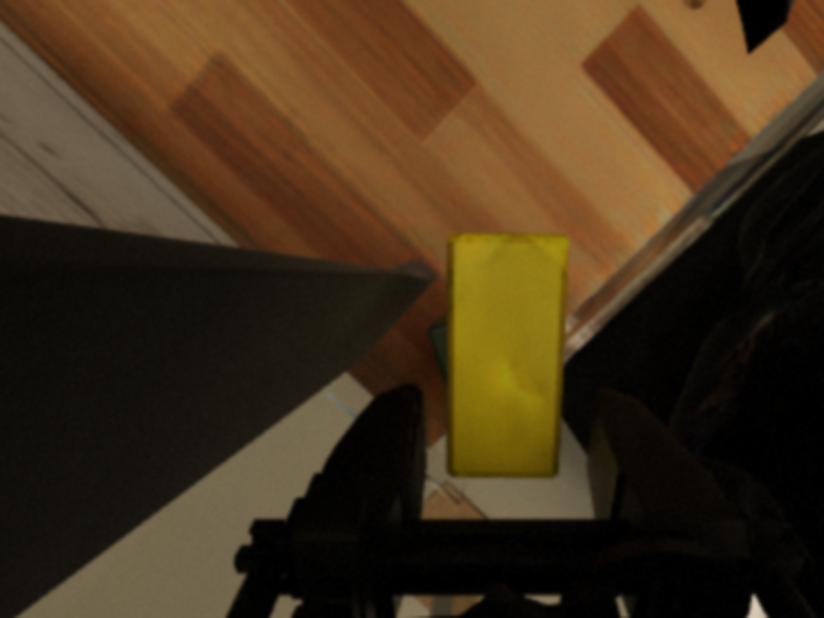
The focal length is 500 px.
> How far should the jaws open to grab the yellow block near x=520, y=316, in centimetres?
~2.7 cm
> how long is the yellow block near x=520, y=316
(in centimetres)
~5.9 cm
